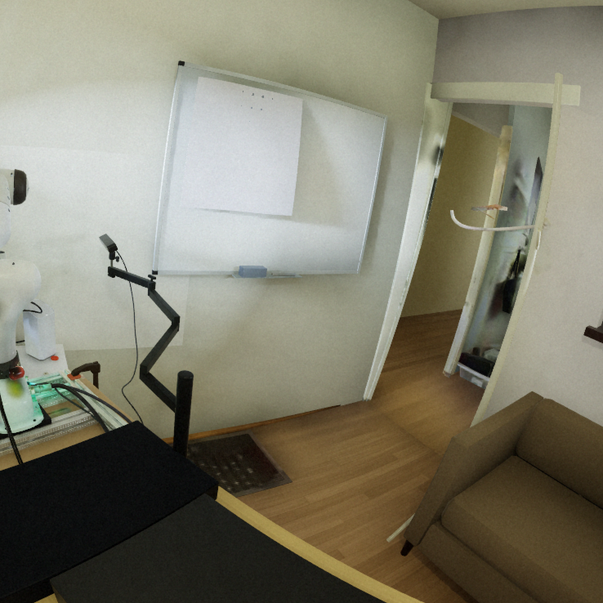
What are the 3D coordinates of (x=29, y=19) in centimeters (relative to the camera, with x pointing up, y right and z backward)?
(100.4, -96.6, -99.1)

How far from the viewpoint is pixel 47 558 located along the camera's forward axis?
0.513m

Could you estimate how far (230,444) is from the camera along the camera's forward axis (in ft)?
6.968

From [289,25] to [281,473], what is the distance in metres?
2.159

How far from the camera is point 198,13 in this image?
1.333 m

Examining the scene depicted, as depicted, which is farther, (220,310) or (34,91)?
(220,310)

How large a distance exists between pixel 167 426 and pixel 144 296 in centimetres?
75.7

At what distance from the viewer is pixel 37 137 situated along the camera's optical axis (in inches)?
47.07

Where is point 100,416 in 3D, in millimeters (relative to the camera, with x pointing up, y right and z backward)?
(-319, -525, -977)

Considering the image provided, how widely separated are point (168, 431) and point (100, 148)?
1.438 metres

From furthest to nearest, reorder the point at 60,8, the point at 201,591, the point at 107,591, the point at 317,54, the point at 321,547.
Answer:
1. the point at 317,54
2. the point at 321,547
3. the point at 60,8
4. the point at 201,591
5. the point at 107,591

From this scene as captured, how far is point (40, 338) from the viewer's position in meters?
1.309

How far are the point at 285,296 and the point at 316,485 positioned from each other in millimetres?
987

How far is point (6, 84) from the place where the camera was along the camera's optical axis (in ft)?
3.444

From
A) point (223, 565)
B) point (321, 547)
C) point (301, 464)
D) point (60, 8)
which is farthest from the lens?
point (301, 464)

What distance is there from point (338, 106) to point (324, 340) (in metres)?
1.292

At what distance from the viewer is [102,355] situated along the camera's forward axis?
1.668m

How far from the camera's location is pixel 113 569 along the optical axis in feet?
1.708

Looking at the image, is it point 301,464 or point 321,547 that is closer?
point 321,547

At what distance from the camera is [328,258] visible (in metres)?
2.166

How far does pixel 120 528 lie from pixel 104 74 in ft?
4.825

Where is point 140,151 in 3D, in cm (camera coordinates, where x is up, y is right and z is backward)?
(58.2, -62.8, -144.3)

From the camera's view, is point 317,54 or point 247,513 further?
point 317,54
